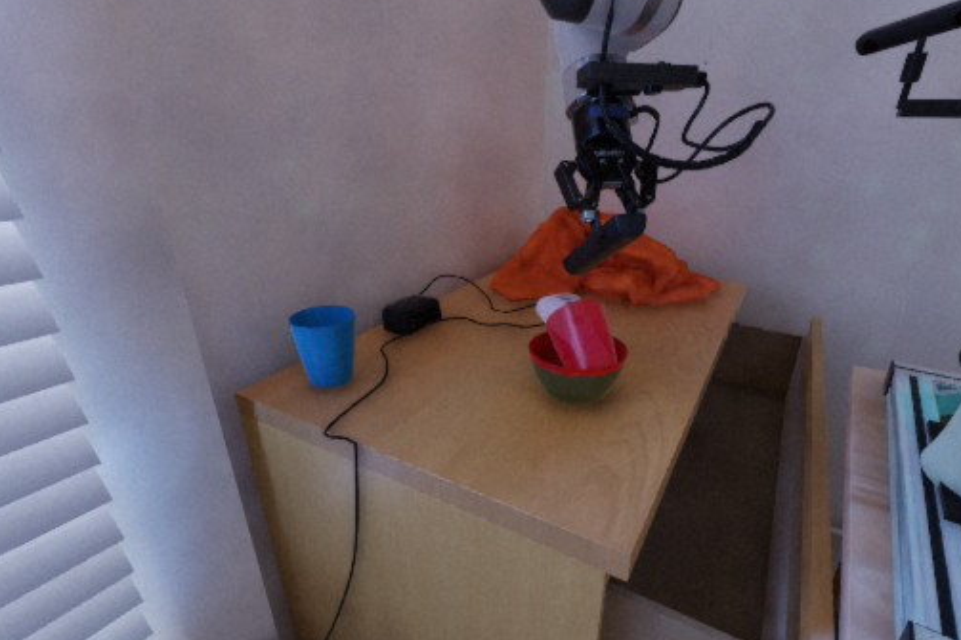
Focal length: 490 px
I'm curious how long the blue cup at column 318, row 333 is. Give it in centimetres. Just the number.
10.5

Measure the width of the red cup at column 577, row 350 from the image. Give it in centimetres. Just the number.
6.6

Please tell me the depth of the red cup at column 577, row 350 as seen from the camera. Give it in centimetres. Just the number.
56.0

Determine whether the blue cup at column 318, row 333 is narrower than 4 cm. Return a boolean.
False

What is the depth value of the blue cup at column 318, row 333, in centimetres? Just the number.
56.4

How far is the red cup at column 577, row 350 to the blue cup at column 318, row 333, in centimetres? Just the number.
29.7

